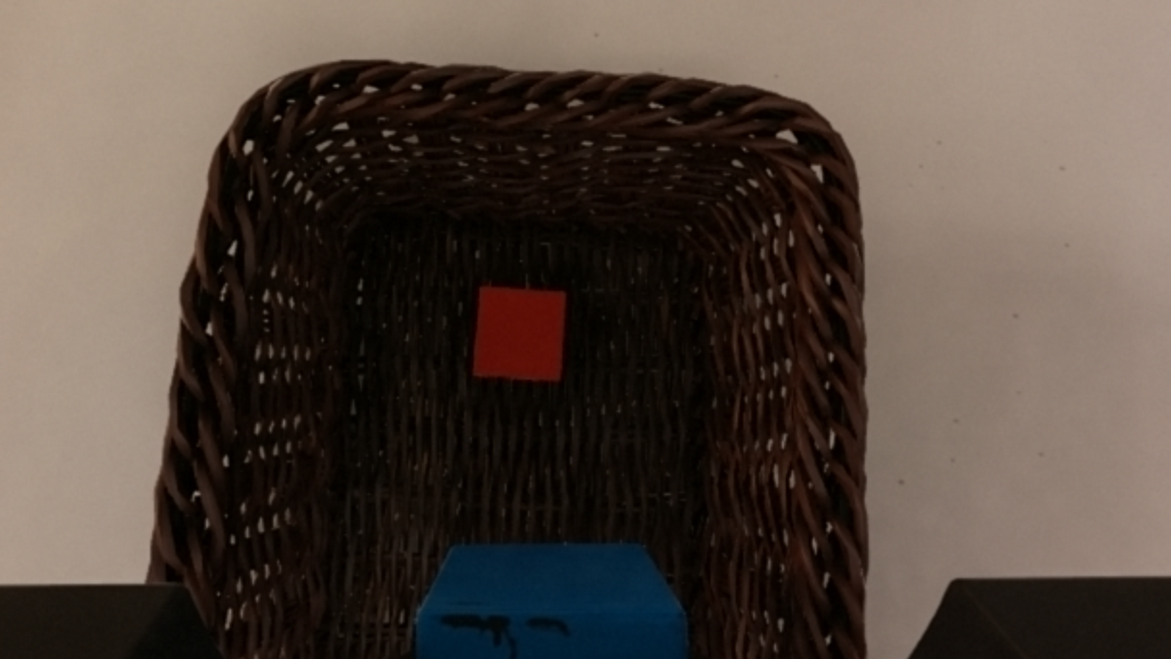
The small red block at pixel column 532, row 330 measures 2.8 centimeters across.
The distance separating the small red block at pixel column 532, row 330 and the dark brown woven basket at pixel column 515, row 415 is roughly 4.1 centimeters.
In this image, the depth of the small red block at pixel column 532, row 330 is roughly 20.5 centimeters.
